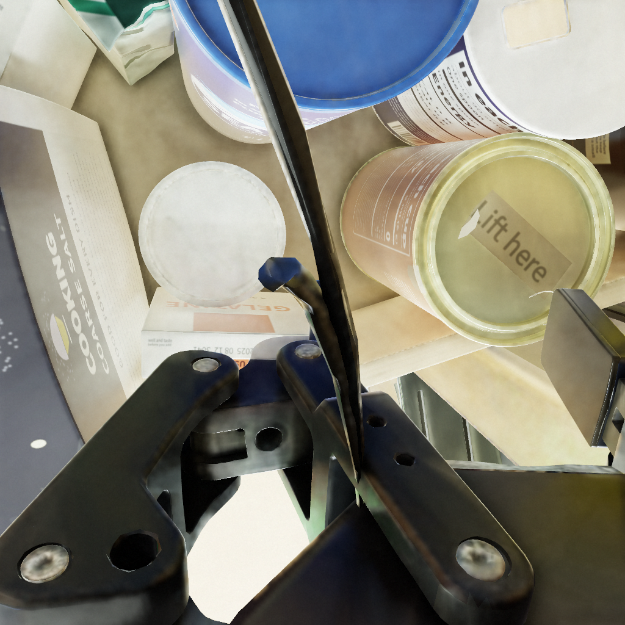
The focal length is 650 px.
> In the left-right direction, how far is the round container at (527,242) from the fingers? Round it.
4 centimeters to the right.
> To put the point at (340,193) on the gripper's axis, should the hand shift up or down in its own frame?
Down.
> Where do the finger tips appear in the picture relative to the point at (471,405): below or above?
Above.
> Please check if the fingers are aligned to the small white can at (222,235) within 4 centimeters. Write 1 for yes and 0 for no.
0
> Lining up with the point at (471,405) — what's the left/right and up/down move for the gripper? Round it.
6 centimeters to the right; 15 centimeters down.
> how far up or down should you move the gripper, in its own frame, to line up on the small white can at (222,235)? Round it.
2 centimeters down.
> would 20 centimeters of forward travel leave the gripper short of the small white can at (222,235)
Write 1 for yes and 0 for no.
0
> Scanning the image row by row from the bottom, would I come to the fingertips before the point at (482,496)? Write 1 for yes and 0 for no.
0.
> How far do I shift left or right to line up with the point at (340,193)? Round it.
2 centimeters to the left.
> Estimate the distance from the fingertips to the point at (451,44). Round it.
6 centimeters.
